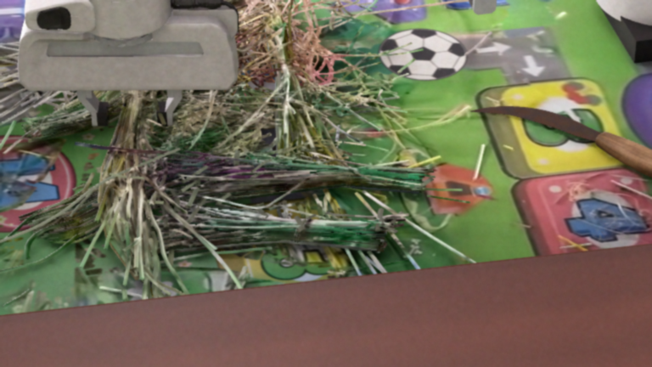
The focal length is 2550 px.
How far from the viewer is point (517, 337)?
1.402 metres

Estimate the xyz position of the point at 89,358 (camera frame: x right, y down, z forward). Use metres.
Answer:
(-0.129, 0.095, 1.387)

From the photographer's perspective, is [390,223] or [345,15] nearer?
[390,223]

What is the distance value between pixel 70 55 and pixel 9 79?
15.2 centimetres

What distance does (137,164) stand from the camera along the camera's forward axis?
229.0cm

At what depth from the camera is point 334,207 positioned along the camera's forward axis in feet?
7.523

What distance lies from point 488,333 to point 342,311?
3.25 inches

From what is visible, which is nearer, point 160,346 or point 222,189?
point 160,346

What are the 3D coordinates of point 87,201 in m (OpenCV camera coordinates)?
(-0.215, 0.016, 2.299)

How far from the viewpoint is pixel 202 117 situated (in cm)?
237.6

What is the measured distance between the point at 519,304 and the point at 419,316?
0.188 feet

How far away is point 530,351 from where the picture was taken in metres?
1.393

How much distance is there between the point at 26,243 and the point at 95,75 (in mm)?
183

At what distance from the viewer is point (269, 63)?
98.14 inches

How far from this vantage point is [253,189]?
229.6 centimetres

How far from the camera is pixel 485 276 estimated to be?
4.745 feet

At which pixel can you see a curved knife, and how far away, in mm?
(626, 147), 2357 mm

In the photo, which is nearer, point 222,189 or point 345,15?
point 222,189
